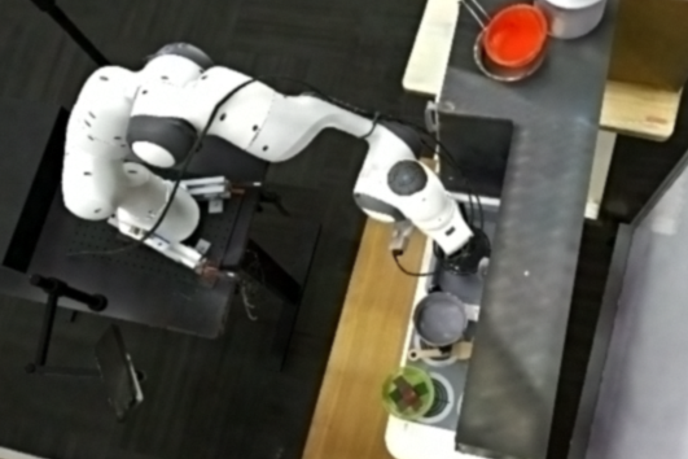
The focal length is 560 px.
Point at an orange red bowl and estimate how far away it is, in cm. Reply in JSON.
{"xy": [508, 40], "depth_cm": 103.5}
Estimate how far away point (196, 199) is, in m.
1.52
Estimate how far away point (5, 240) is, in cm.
150.7
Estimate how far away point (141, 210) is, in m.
1.30
